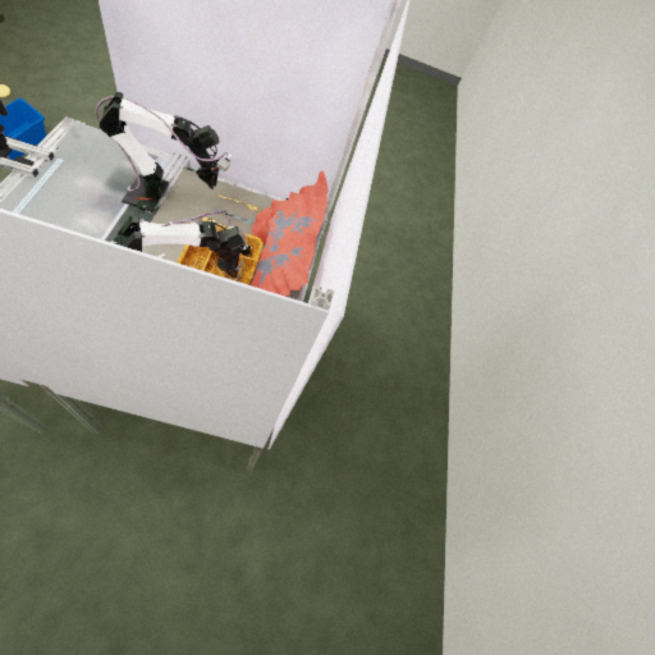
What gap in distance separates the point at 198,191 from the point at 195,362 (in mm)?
1269

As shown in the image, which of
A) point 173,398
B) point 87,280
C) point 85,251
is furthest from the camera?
point 173,398

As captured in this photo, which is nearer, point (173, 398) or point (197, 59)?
point (173, 398)

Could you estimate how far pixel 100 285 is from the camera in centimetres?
65.5

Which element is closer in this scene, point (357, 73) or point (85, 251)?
point (85, 251)

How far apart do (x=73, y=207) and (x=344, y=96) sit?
1214 mm

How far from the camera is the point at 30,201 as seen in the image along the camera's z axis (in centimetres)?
159.7

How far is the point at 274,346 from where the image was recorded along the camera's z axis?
2.350 feet

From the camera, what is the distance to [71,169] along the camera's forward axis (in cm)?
172.4

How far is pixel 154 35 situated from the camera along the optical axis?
58.67 inches

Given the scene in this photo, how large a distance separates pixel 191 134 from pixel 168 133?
8.8 centimetres

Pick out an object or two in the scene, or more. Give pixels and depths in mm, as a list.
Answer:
- red cloth (292, 259): 1459 mm

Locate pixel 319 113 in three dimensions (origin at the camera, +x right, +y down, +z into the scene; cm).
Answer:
(-3.5, -89.3, 161.7)

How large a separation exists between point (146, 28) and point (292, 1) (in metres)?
0.59

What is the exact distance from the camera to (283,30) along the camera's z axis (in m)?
1.39

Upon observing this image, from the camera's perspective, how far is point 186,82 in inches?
63.75

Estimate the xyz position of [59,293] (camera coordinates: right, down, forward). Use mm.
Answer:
(-488, -62, 707)

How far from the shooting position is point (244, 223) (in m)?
1.82
